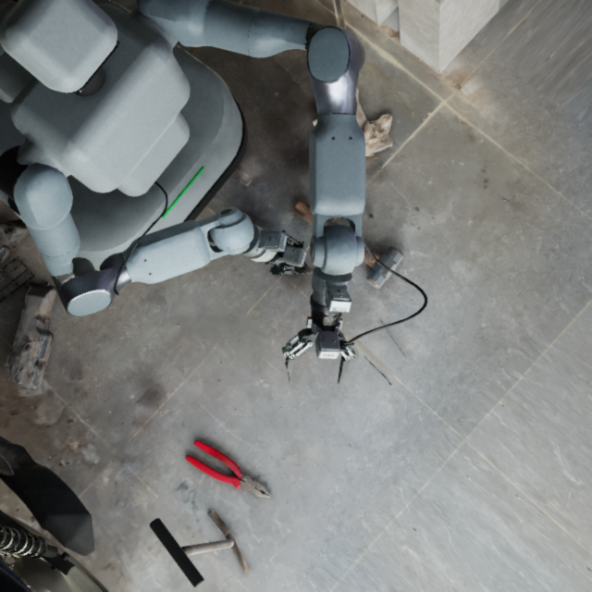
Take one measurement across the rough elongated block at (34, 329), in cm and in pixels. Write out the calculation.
Real size ≈ 28.0 cm
Edge pixels: (21, 384), (47, 282)
Size in the image = √((47 − 21)² + (384 − 282)²) = 105 px
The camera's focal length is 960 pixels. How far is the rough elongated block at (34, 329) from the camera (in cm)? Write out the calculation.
Distance = focal length × real size / size in the image = 960 × 28.0 / 105 = 256.0 cm
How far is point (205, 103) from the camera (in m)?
2.320
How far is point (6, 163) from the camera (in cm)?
178.2
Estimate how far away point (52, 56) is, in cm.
151.5
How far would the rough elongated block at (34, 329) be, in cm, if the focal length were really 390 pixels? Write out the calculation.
Distance = focal length × real size / size in the image = 390 × 28.0 / 105 = 104.0 cm
